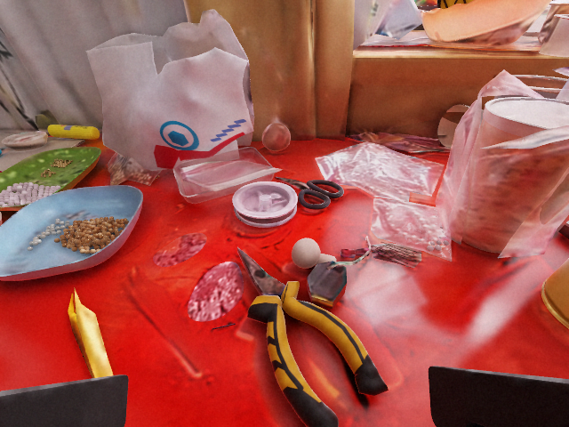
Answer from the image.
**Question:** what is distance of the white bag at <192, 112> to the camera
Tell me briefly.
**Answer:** That's 30.3 centimeters.

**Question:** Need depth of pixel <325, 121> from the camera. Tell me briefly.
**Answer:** Roughly 45.7 centimeters from the viewpoint.

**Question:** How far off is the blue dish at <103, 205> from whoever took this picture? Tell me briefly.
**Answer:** Somewhere near 31.5 centimeters.

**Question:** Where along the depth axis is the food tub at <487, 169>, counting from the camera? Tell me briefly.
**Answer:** Close to 21.5 centimeters.

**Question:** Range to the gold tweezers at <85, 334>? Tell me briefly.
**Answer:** Approximately 18.8 centimeters.

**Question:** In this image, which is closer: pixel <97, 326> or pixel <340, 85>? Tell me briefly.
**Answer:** I'd say pixel <97, 326>.

